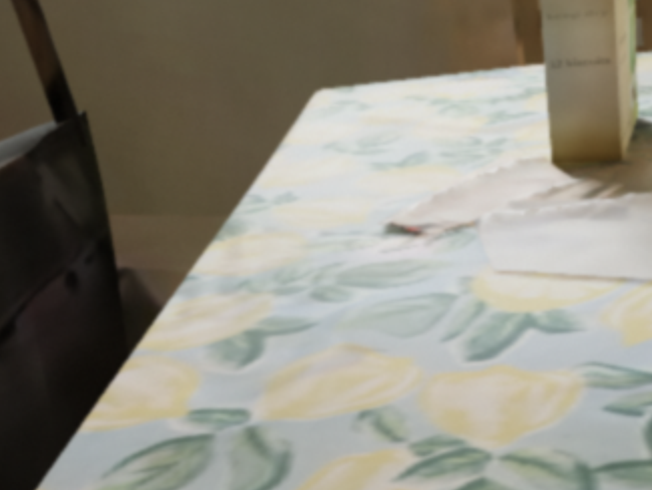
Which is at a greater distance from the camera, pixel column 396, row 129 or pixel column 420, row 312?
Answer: pixel column 396, row 129
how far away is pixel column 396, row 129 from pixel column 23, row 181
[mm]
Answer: 316
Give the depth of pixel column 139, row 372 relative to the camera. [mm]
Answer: 501
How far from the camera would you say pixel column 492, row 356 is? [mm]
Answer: 453
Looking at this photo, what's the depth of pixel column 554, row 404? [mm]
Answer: 402
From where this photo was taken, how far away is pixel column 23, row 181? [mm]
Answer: 732
